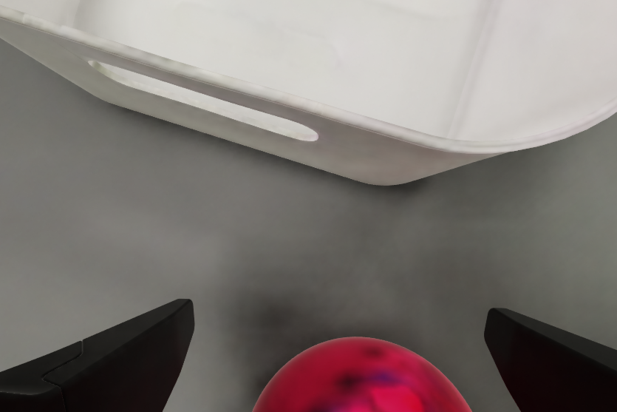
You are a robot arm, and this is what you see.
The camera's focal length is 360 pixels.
> How far does the TCP still need to travel forward to reach the level of point [239, 259]? No need to be exact. Tell me briefly.
Roughly 6 cm.
> Give me the side offset to point [260, 49], measured from the fingertips. No need to be exact. Tell me briefly.
Looks like 3 cm left.
> Is point [260, 49] still farther away than 4 cm along the line the tool tip is pointing? (Y/N)
Y.
